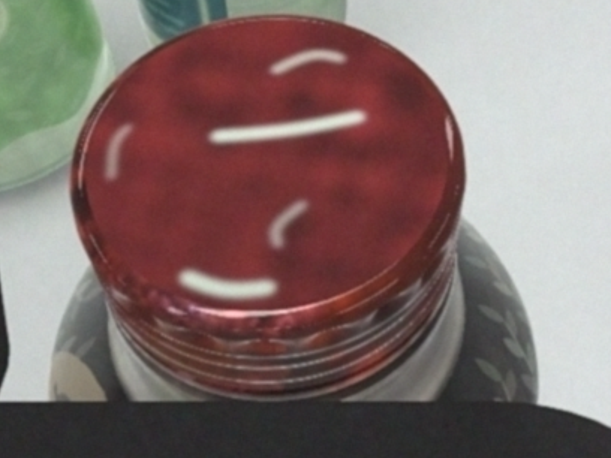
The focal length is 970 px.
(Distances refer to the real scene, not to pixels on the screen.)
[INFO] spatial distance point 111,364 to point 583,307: 14.4 centimetres.
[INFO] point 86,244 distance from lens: 8.6 centimetres.
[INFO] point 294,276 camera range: 8.2 centimetres.
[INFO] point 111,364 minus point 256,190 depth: 2.6 centimetres.
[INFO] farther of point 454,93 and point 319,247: Point 454,93.
